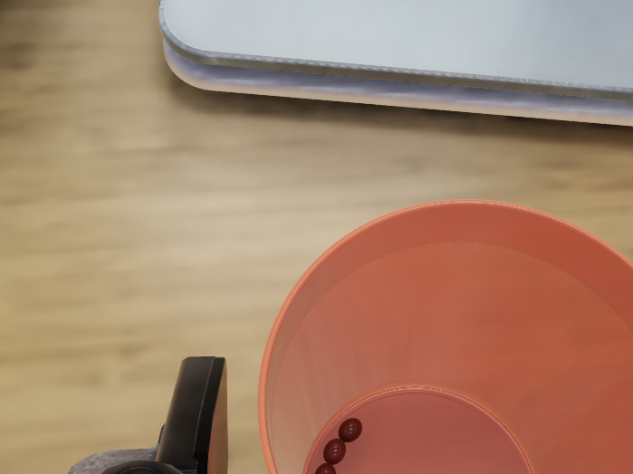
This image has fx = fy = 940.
- the surface at 570,85 alignment move from the tool axis: right by 4.1 centimetres, up by 4.1 centimetres
- end effector tip to the surface at 53,206 distance: 13.6 centimetres
- the surface at 570,85 ahead of fingertips along the gripper's pointing direction: 9.6 centimetres
